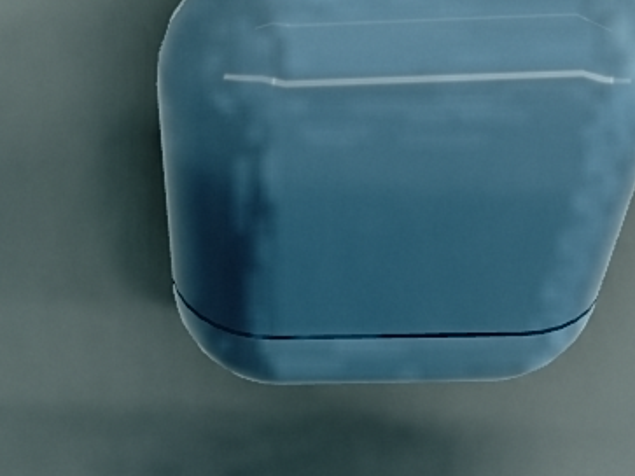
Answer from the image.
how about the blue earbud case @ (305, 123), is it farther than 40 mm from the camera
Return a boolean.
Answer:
true
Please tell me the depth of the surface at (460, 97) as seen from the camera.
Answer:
71 mm
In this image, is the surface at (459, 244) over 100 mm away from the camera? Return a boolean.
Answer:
false
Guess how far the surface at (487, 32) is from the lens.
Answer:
70 mm
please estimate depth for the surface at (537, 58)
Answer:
70 mm
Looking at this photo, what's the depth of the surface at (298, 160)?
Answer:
72 mm
